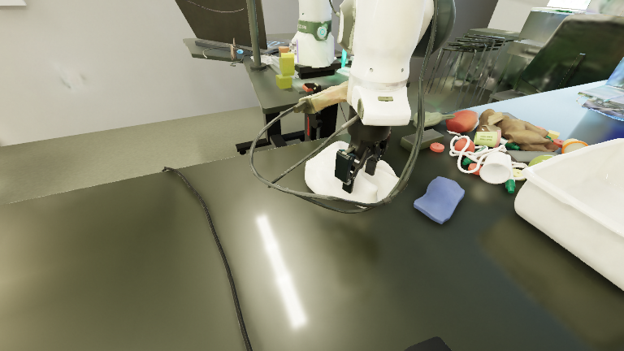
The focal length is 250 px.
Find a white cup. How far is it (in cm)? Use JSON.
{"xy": [497, 171], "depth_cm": 60.9}
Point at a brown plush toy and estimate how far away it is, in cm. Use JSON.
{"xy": [524, 134], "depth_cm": 68.3}
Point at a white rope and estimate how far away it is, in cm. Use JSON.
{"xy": [504, 149], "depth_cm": 66.2}
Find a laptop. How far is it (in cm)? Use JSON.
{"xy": [608, 92], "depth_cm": 105.1}
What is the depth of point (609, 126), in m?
0.834
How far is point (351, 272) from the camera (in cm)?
41.1
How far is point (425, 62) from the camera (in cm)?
36.9
